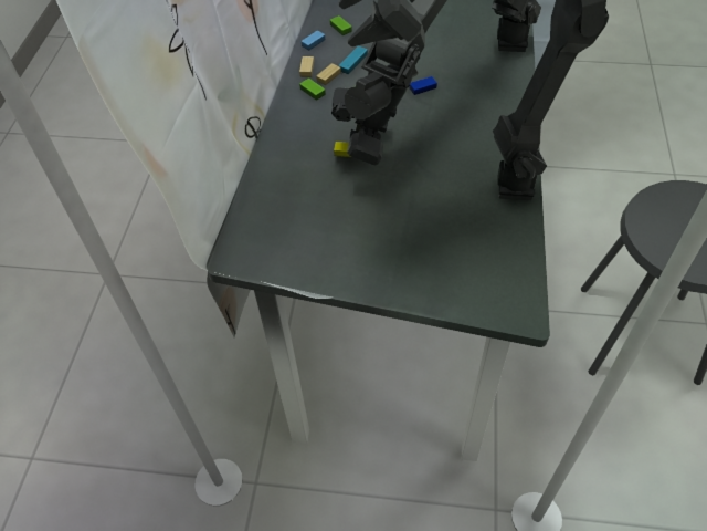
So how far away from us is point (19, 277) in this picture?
roughly 2.18 metres
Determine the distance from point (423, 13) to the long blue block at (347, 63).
roughly 0.41 metres
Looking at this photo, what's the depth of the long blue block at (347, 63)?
roughly 1.56 metres
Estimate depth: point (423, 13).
roughly 1.18 metres
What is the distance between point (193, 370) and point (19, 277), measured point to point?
roughly 0.69 metres
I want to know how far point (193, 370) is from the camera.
roughly 1.96 metres
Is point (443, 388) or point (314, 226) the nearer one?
point (314, 226)
